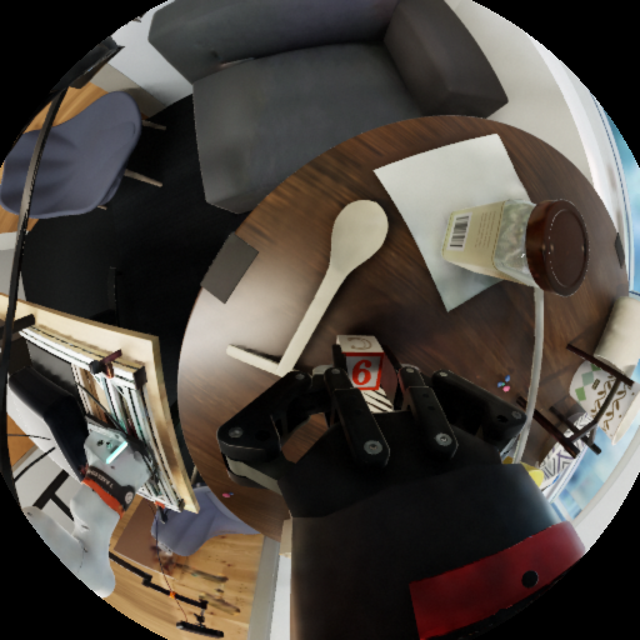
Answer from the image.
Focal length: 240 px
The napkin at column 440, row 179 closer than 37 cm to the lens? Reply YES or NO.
YES
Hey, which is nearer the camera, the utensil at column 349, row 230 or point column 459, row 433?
point column 459, row 433
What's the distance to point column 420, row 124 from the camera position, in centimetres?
13.9 cm
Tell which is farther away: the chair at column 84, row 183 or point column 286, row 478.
the chair at column 84, row 183
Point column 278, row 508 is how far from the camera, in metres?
0.268 m
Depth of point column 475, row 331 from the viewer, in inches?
7.4 in
